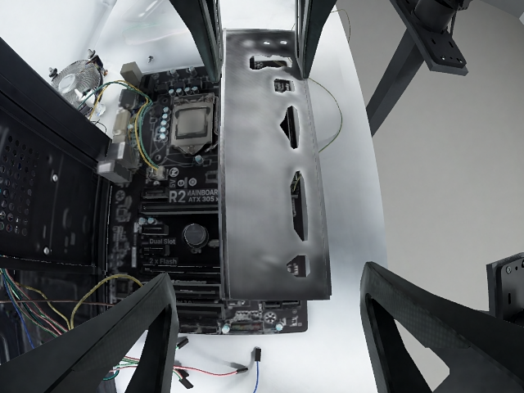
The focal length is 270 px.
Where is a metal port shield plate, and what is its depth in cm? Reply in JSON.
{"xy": [254, 182], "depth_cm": 12.8}
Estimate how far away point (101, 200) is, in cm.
25.8
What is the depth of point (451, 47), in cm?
31.4
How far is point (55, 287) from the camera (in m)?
0.24
